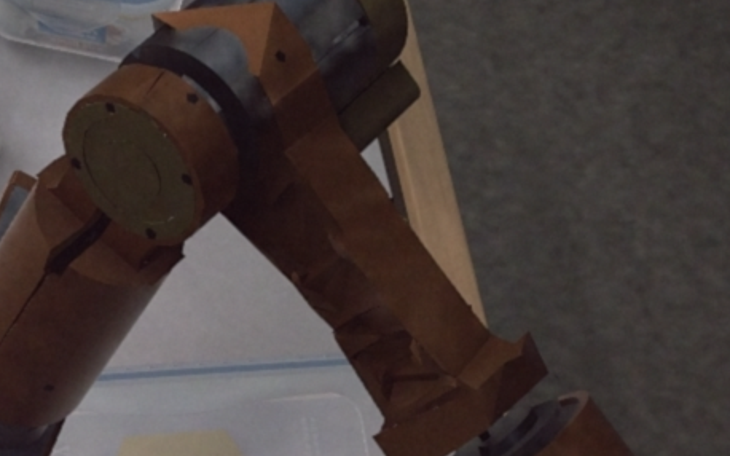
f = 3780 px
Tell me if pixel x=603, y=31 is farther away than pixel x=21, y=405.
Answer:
Yes
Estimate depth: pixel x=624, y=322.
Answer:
Approx. 2.40 meters
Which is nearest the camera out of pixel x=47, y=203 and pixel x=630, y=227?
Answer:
Pixel x=47, y=203
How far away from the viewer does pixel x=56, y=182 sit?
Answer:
Approx. 1.01 meters
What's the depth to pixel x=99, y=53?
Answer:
Approx. 1.70 meters
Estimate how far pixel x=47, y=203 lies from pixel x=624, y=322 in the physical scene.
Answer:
Approx. 1.41 meters
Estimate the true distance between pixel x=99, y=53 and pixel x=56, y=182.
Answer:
Approx. 0.69 meters
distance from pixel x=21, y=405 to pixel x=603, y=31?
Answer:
Approx. 1.55 meters
